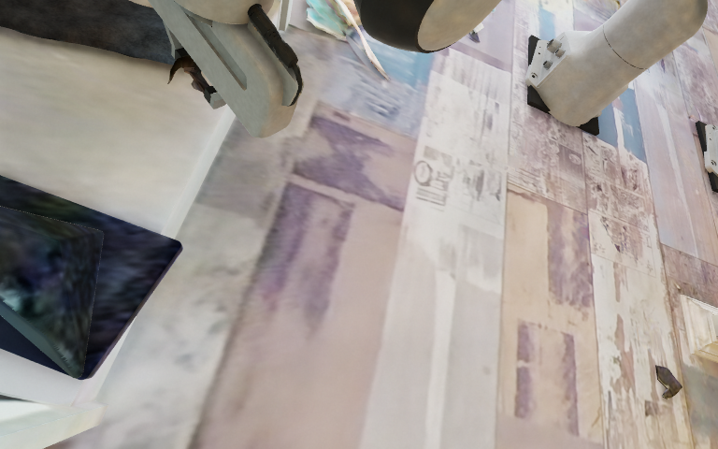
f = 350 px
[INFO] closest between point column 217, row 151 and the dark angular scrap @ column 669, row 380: point column 217, row 151
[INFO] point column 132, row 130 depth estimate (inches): 15.1
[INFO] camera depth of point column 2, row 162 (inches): 13.1
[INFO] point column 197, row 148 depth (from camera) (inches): 15.7
